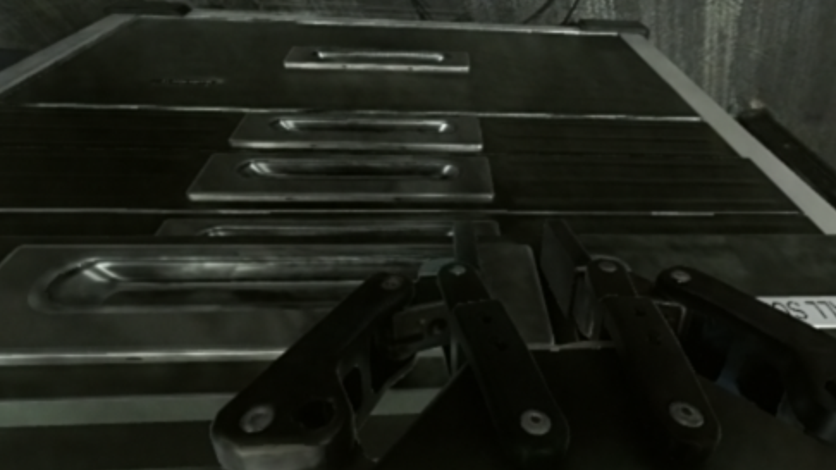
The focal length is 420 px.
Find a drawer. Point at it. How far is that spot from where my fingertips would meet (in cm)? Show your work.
Where the fingertips would meet: pixel (509, 243), depth ≈ 16.7 cm
Drawer: pixel (532, 83), depth ≈ 45.1 cm
Ahead = object depth - fingertip depth = 45.1 - 16.7 = 28.4 cm
Right of the fingertips ≈ 5.6 cm
Down from the fingertips ≈ -17.3 cm
Total distance = √(ahead² + right² + down²) = √(28.4² + 5.6² + (-17.3)²) = 33.7 cm
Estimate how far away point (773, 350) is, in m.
0.095
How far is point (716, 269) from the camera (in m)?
0.178
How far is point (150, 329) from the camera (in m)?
0.137
